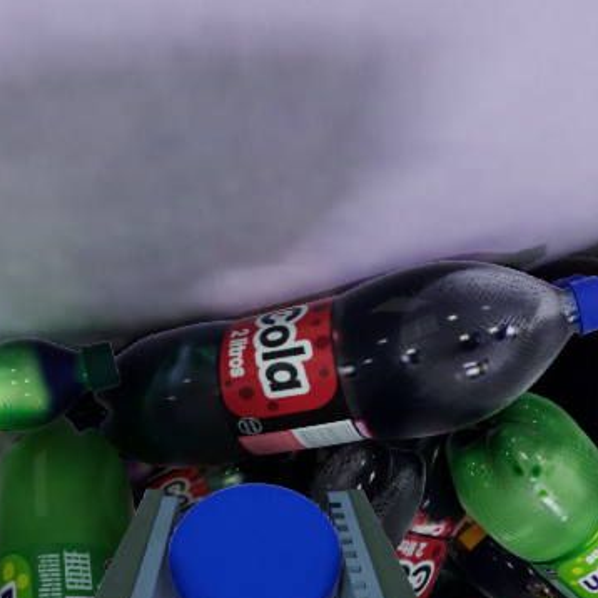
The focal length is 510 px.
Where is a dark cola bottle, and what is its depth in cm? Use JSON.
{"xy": [313, 369], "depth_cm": 25.9}
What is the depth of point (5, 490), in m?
0.257
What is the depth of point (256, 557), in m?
0.072
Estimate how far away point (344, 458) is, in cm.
28.3
